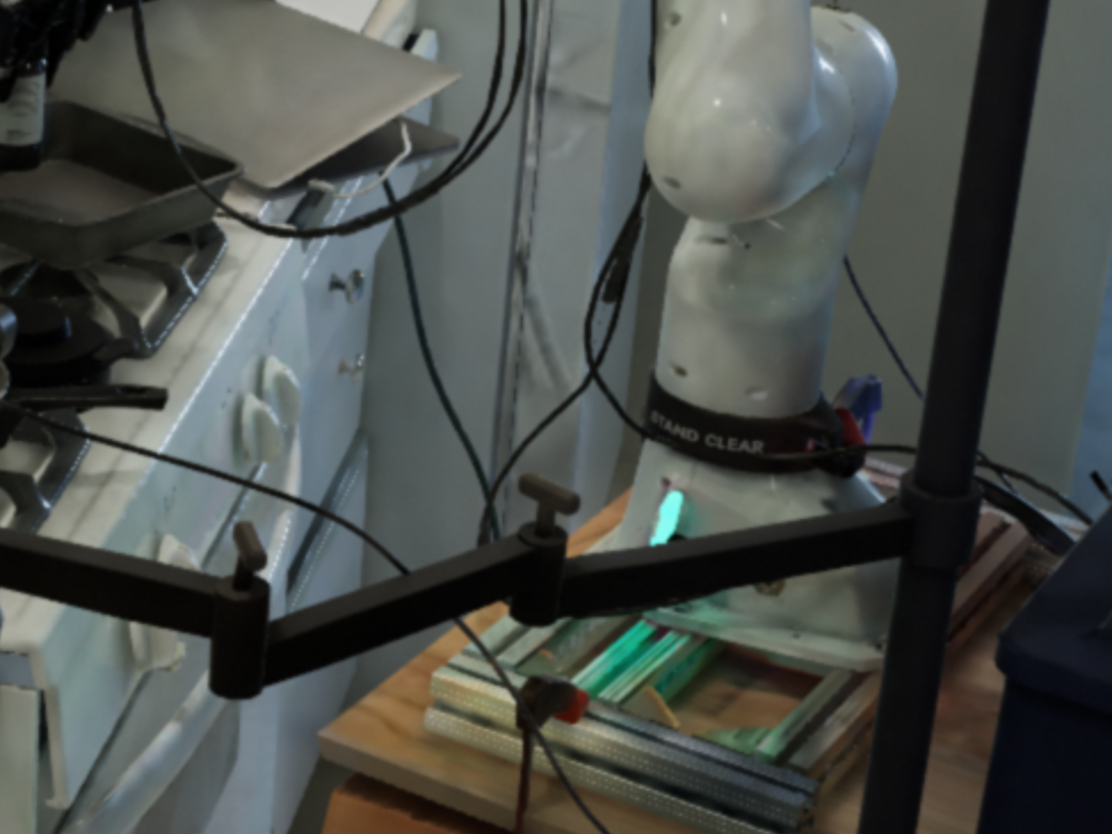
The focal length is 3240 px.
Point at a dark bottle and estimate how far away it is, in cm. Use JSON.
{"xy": [7, 151], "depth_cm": 260.2}
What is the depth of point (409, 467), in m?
3.576
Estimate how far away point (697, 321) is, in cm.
212.2
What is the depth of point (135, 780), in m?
2.138
